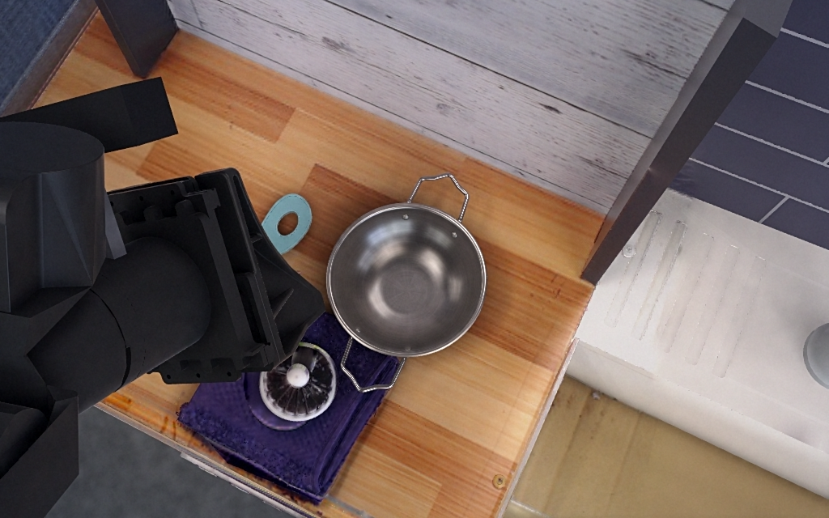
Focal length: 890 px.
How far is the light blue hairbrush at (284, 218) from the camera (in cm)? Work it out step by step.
Real size ≈ 3.0 cm
Edge pixels: (272, 206), (303, 237)
Apparent size = √((303 − 272)² + (237 − 206)²) = 44 px
Depth = focal length × real size / apparent size = 890 × 3.0 / 44 = 60.7 cm
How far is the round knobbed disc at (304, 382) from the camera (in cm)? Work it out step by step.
Real size ≈ 4.7 cm
Edge pixels: (268, 409), (333, 361)
Apparent size = √((333 − 268)² + (409 − 361)²) = 81 px
Depth = focal length × real size / apparent size = 890 × 4.7 / 81 = 51.6 cm
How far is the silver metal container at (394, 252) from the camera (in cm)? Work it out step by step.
Real size ≈ 9.8 cm
Edge pixels: (358, 217), (450, 344)
Apparent size = √((450 − 358)² + (344 − 217)²) = 157 px
Depth = focal length × real size / apparent size = 890 × 9.8 / 157 = 55.6 cm
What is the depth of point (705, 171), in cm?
55.8
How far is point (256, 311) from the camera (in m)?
0.429
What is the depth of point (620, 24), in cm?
40.1
